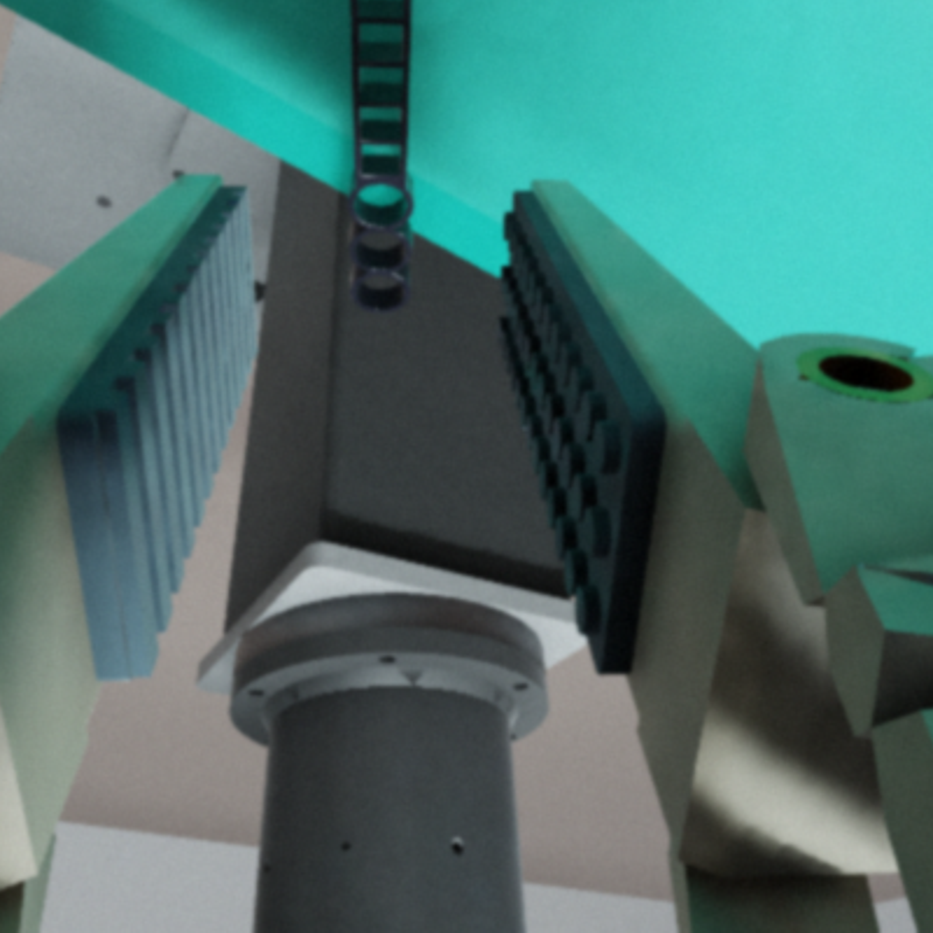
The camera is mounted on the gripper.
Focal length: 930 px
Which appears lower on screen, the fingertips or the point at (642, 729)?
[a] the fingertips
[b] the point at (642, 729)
[b] the point at (642, 729)
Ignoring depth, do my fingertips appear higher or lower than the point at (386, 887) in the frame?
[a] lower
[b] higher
[b] higher
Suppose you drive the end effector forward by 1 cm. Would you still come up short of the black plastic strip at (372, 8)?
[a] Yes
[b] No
[a] Yes
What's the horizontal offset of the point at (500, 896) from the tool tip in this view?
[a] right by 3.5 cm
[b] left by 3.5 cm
[a] right by 3.5 cm
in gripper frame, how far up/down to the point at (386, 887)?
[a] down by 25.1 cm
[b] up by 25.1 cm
[a] down by 25.1 cm
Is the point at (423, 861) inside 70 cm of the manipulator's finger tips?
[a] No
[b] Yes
[b] Yes
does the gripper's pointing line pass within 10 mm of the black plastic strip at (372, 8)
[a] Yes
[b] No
[b] No
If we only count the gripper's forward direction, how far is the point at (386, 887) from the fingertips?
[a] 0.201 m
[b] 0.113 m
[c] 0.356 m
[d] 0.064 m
[b] 0.113 m
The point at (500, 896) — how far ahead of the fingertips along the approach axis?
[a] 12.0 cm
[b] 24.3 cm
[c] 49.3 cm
[a] 12.0 cm
